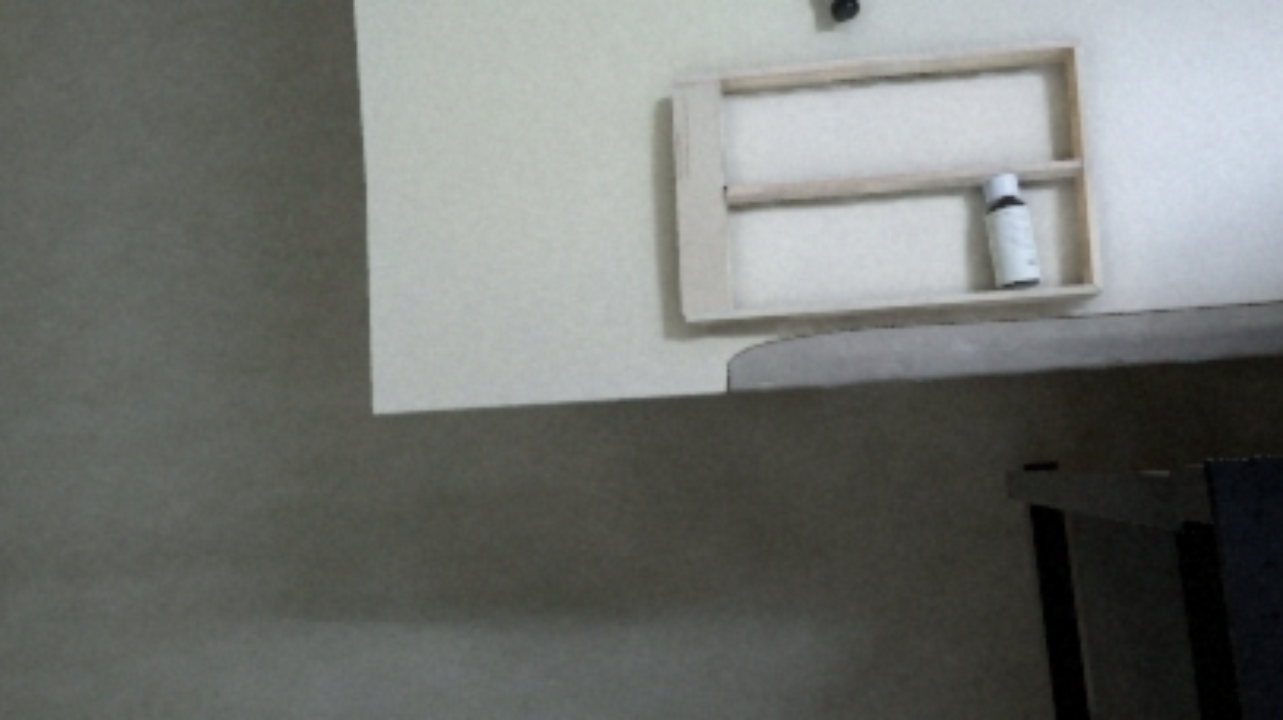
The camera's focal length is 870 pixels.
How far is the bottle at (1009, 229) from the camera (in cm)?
59.5
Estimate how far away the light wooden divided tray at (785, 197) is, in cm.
59.5
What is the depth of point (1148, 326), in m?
0.591
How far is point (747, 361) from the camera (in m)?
0.641
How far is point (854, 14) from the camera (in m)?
0.648
